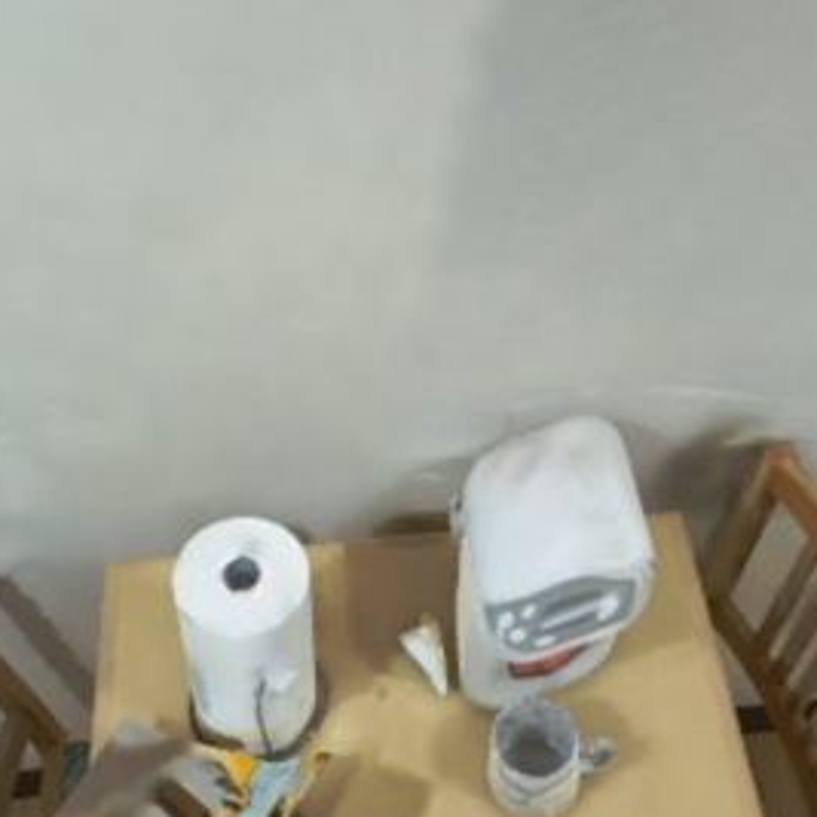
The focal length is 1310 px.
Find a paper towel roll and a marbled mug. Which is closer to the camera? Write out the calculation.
Paper towel roll: pixel (221, 601), depth ≈ 134.5 cm
Marbled mug: pixel (530, 751), depth ≈ 151.0 cm
Depths: 134.5 < 151.0
Closer to the camera: paper towel roll
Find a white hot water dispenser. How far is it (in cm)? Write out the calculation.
Location: (537, 509)
Edge pixels: (508, 444), (576, 681)
Size in pixels = √((576 − 508)² + (681 − 444)²) = 247 px
Physical size ≈ 29.7 cm
Distance = focal length × physical size / size in pixels = 1310 × 29.7 / 247 = 157.5 cm
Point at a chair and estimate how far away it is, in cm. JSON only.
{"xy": [794, 491], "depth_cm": 163.7}
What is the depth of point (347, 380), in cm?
153.8
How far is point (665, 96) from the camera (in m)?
1.26
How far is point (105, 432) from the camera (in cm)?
157.9
